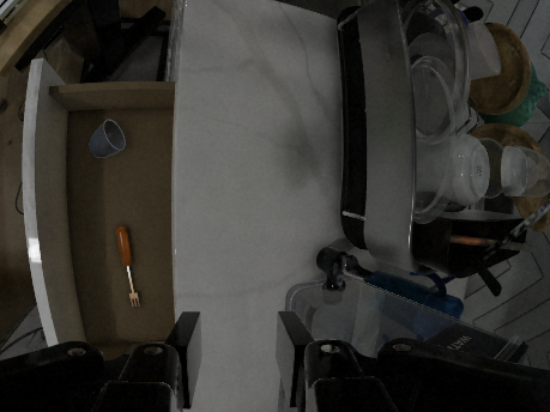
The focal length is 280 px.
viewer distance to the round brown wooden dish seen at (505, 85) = 11.7 in.
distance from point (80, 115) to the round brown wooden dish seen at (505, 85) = 26.6 in.
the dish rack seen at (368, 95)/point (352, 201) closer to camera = The dish rack seen at (368, 95).
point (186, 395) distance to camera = 2.5 in.
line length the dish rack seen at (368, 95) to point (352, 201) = 5.4 in.
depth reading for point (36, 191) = 10.2 in.
